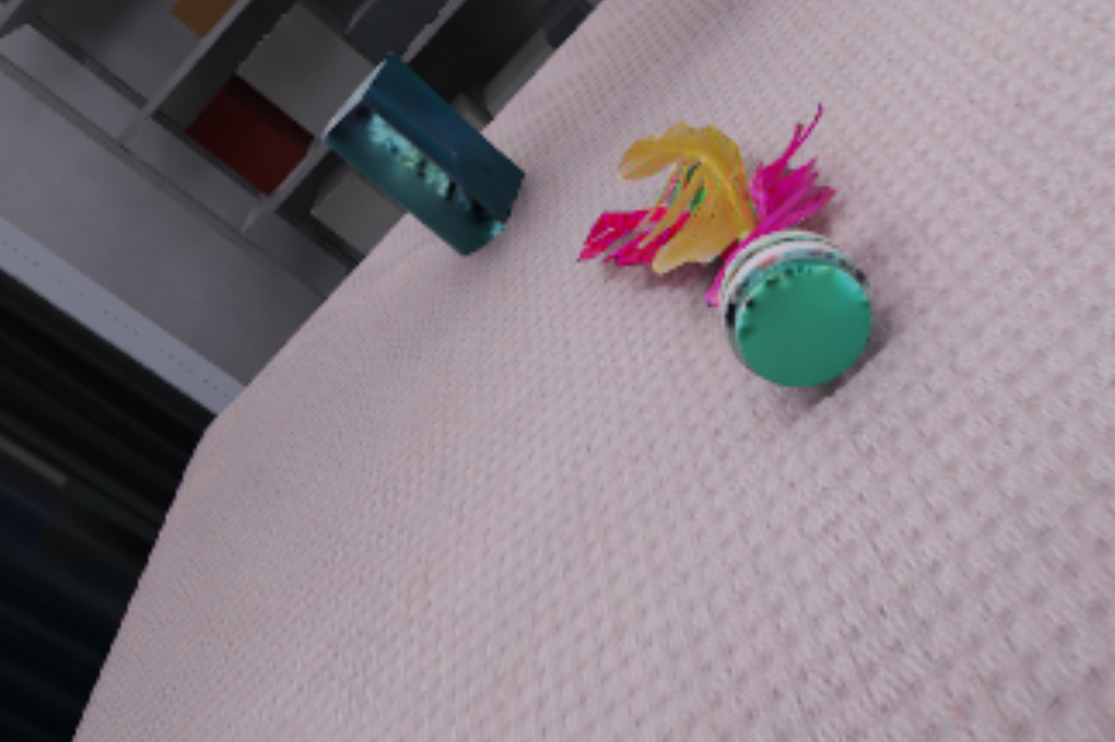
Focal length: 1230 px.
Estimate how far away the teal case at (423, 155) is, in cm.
65.5
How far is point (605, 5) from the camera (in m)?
0.870
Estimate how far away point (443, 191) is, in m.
0.670
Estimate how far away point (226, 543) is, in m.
0.691
